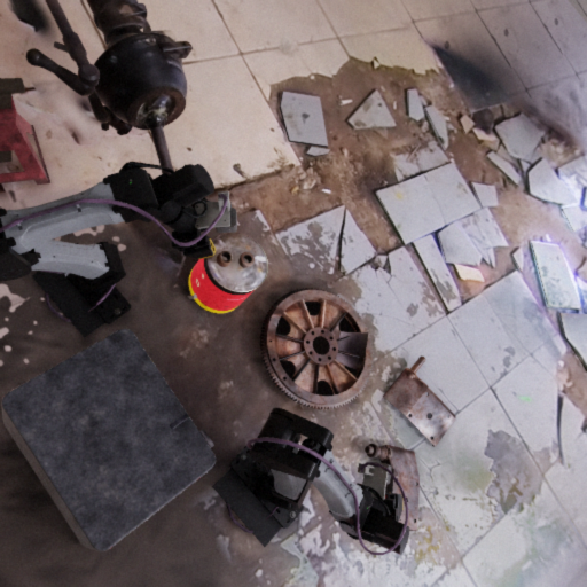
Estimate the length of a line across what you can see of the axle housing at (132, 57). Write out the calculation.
Actual size ≈ 20.4 cm
Edge pixels: (90, 107), (156, 31)
Apparent size = √((156 - 90)² + (107 - 31)²) = 101 px
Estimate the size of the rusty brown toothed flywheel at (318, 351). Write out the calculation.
Actual size ≈ 31.9 cm
Edge pixels: (272, 305), (360, 393)
Apparent size = √((360 - 272)² + (393 - 305)²) = 124 px
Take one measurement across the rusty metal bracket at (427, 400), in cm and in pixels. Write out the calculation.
Actual size ≈ 20.0 cm
Edge pixels: (400, 373), (451, 424)
Apparent size = √((451 - 400)² + (424 - 373)²) = 72 px
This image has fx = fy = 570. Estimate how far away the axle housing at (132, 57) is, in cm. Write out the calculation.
Depth = focal length × actual size / apparent size = 570 × 20.4 / 101 = 115.1 cm
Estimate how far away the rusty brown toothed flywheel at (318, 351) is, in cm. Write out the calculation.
Depth = focal length × actual size / apparent size = 570 × 31.9 / 124 = 146.6 cm
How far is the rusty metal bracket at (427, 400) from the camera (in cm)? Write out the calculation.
Depth = focal length × actual size / apparent size = 570 × 20.0 / 72 = 158.3 cm
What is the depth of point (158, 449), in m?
1.05
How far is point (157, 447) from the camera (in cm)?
105.1
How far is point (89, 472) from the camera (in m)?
0.99
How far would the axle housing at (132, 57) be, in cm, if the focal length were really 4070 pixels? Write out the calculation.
Depth = focal length × actual size / apparent size = 4070 × 20.4 / 101 = 822.1 cm
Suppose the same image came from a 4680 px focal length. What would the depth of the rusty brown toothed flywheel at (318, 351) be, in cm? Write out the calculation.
Depth = focal length × actual size / apparent size = 4680 × 31.9 / 124 = 1204.0 cm
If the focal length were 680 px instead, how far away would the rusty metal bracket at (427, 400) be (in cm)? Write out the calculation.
Depth = focal length × actual size / apparent size = 680 × 20.0 / 72 = 188.9 cm
